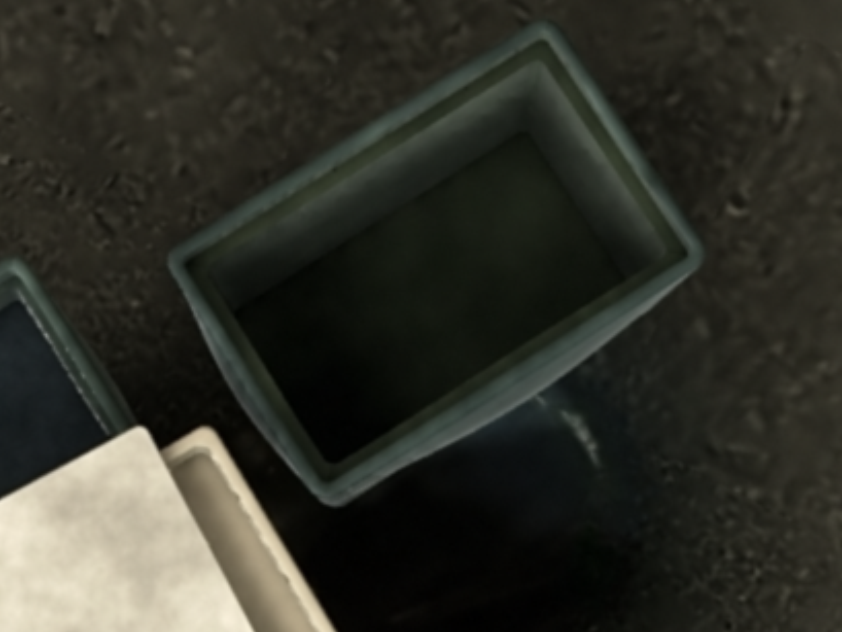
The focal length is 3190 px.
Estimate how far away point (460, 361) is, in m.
4.647
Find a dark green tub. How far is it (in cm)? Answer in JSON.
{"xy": [330, 262], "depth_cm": 467.7}
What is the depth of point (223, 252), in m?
4.307
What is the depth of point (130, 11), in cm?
477.6
